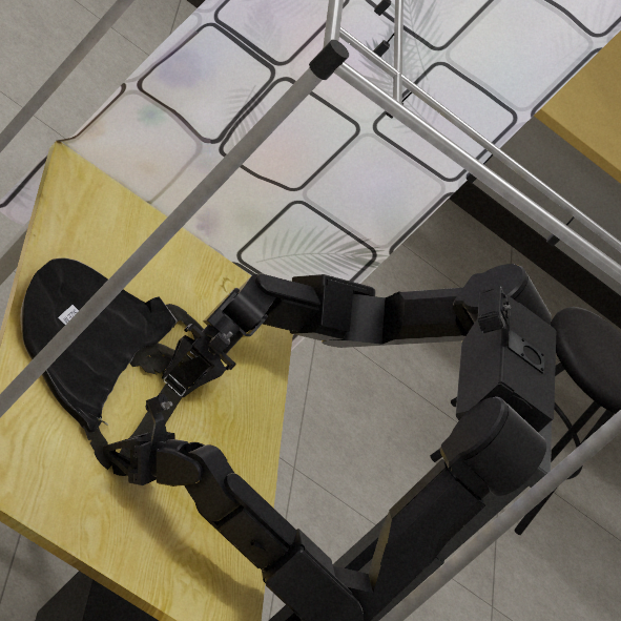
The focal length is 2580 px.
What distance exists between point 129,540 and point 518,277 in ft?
2.679

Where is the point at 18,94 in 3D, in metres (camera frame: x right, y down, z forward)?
(-0.698, -0.517, 6.156)

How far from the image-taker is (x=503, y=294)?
163.80 inches

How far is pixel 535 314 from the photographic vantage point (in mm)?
4309

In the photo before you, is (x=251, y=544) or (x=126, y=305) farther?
(x=126, y=305)

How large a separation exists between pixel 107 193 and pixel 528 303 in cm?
82.5

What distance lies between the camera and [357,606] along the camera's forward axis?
404.7cm

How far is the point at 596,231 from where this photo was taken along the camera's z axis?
3.532 meters

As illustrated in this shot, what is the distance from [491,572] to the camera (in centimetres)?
616.4

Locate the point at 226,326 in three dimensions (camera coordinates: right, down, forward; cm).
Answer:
(-14.2, 2.7, 436.3)

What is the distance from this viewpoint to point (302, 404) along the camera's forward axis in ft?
19.993

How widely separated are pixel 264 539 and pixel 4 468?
423 mm

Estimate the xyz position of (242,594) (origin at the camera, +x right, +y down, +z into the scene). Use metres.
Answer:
(-0.110, 0.456, 4.142)

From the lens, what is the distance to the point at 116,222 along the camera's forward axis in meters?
4.616

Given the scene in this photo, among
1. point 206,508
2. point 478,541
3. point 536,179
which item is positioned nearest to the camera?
point 536,179

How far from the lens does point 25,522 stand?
389.8 cm

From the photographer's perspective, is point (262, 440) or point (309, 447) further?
point (309, 447)

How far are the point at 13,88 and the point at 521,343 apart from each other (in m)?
2.296

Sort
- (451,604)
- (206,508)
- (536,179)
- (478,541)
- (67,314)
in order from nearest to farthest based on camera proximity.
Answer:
1. (536,179)
2. (478,541)
3. (206,508)
4. (67,314)
5. (451,604)

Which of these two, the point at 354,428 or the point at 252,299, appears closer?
the point at 252,299

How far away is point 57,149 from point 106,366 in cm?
54.2

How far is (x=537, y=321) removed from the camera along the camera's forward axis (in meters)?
4.298
